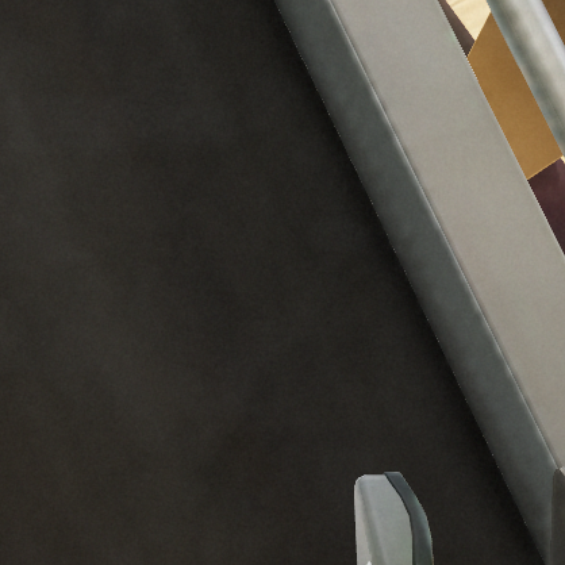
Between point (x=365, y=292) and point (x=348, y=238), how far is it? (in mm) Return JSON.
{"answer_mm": 21}
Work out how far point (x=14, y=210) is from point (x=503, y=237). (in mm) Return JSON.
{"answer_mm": 213}
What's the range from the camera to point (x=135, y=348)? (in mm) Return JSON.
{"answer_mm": 387}
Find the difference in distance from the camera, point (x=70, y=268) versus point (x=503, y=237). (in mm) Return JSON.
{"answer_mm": 145}
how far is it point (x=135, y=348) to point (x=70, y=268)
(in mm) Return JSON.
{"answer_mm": 39}
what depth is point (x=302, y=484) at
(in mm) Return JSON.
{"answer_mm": 382}
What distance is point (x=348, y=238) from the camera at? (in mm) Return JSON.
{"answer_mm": 385}
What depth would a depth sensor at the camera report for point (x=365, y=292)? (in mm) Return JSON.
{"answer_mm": 383}
